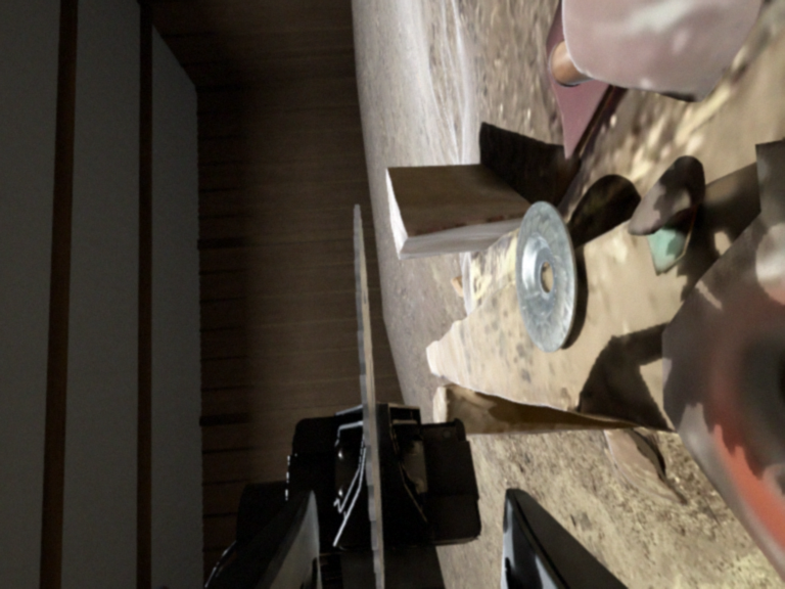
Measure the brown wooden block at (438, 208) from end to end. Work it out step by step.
Real span ≈ 12.7 cm
Edges: (390, 214), (526, 199)
Span in the image = sqrt((526 - 390)^2 + (214 - 199)^2) = 137 px
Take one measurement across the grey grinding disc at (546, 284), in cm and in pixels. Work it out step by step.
Real span ≈ 9.2 cm
Edges: (546, 201), (546, 352)
Span in the image = 352 - 201 = 151 px
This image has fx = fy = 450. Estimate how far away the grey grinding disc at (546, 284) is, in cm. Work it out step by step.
Depth = focal length * real span / span in the image = 450 * 9.2 / 151 = 27.4 cm
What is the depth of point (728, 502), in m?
0.138
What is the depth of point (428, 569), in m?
0.240
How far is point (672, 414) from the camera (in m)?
0.161
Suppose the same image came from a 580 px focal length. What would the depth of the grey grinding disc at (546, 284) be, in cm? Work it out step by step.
Depth = focal length * real span / span in the image = 580 * 9.2 / 151 = 35.3 cm
